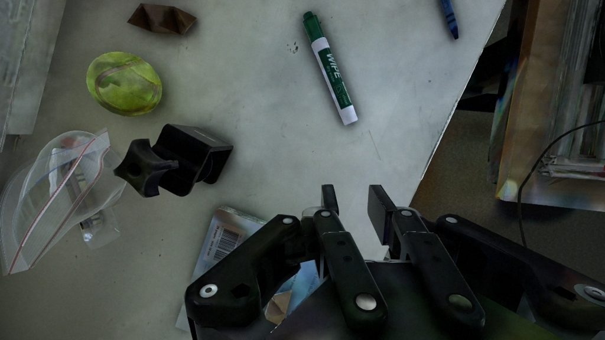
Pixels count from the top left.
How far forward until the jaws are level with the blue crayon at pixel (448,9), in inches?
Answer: 5.9
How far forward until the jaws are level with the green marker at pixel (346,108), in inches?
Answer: 4.9
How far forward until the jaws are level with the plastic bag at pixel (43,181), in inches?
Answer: 4.8
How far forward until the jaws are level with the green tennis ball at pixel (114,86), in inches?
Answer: 3.6
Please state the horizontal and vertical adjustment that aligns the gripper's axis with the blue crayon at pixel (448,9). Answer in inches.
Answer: right 4.5; up 5.5
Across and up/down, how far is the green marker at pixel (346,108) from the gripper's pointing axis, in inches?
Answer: right 0.5; up 1.8
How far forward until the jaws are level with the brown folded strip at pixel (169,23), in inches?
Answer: 5.9
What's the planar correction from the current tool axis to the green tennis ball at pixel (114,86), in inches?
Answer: left 8.0; up 2.7
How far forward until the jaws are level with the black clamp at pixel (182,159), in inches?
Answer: 2.6
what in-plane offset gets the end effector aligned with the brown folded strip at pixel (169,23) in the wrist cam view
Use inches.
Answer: left 6.7; up 5.1
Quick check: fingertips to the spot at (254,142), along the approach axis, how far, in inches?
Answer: 5.3
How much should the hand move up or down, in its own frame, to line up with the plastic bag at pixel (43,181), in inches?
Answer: down 1.5
